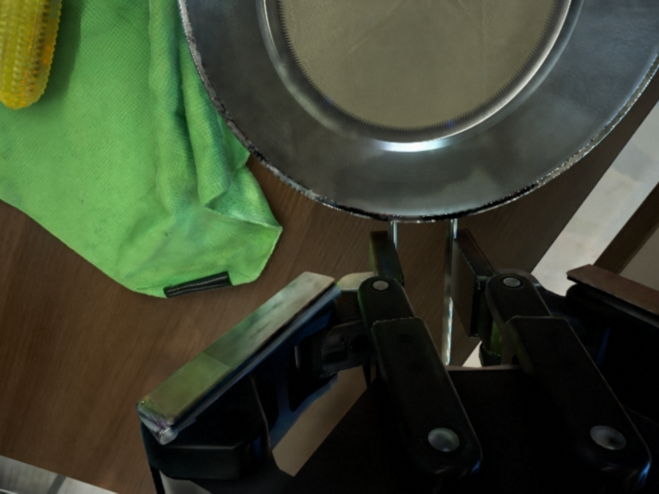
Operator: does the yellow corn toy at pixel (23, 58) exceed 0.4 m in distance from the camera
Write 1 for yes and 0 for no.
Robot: 0
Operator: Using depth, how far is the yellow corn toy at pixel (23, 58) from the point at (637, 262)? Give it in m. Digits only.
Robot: 0.321
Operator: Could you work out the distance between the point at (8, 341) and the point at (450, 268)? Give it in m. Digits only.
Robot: 0.366
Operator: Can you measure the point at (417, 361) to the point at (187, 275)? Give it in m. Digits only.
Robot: 0.275
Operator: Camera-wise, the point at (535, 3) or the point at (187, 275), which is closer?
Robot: point at (535, 3)
